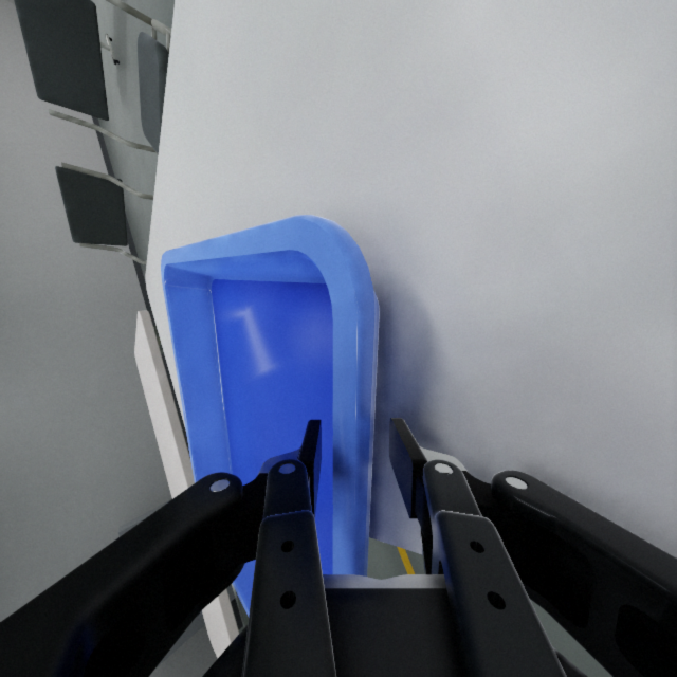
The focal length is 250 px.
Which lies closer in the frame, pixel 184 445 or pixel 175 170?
pixel 175 170

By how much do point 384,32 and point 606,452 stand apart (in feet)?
0.592

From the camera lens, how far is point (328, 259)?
0.088 metres

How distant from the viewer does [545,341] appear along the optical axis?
0.086 meters

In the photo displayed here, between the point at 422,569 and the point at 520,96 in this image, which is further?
the point at 422,569

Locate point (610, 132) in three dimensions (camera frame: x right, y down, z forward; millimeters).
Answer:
(74, -56, 68)

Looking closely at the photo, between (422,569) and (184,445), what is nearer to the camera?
(184,445)

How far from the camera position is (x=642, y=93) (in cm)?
6.3

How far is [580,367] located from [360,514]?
0.098m

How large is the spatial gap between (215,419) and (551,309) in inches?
14.17

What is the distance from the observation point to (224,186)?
232 mm

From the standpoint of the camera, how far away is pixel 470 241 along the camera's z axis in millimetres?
96

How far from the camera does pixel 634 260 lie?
0.226ft

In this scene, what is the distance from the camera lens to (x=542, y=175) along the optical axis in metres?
0.079

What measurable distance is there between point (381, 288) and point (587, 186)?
3.06 inches

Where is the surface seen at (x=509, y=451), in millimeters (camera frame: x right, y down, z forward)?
(68, 45, 99)

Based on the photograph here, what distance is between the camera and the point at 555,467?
0.090m

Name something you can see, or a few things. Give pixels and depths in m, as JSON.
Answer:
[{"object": "chair", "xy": [135, 193], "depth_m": 1.440}]
